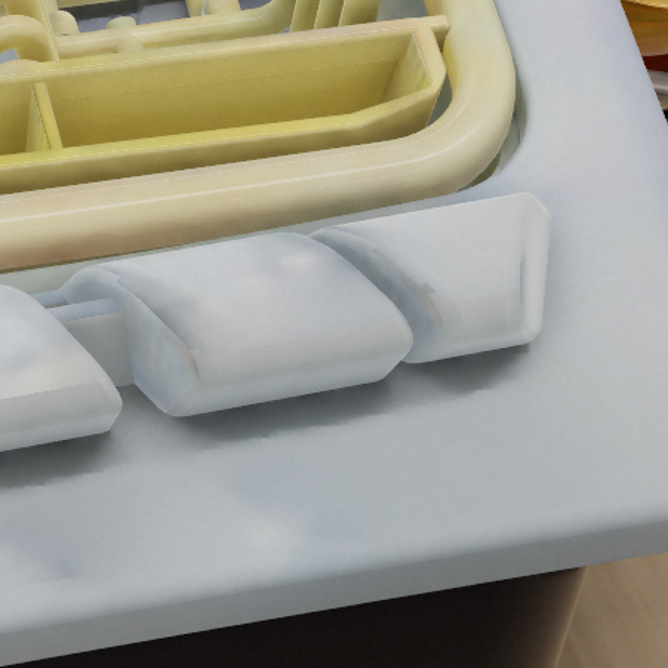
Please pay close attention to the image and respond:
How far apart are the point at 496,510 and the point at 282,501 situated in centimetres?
2.8

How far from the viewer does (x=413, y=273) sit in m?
0.477

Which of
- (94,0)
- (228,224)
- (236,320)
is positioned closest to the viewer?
(236,320)

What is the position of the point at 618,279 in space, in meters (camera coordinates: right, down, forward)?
(0.039, -0.007, 0.502)

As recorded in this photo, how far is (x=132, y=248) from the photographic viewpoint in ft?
1.653

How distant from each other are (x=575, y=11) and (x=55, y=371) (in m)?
0.107

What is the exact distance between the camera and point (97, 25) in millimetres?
593

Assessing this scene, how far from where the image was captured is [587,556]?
48.4cm

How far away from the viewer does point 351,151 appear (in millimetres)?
508

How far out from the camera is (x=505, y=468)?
483 millimetres

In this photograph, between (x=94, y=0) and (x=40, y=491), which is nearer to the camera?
(x=40, y=491)

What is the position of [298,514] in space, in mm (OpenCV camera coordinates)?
(-5, 23, 477)

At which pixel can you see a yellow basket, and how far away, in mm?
(92, 181), 509 mm

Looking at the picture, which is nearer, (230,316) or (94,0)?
(230,316)

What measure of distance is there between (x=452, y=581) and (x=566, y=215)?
0.057m

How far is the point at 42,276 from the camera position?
1.627ft

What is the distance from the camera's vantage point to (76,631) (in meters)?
0.470

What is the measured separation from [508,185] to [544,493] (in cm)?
5.1
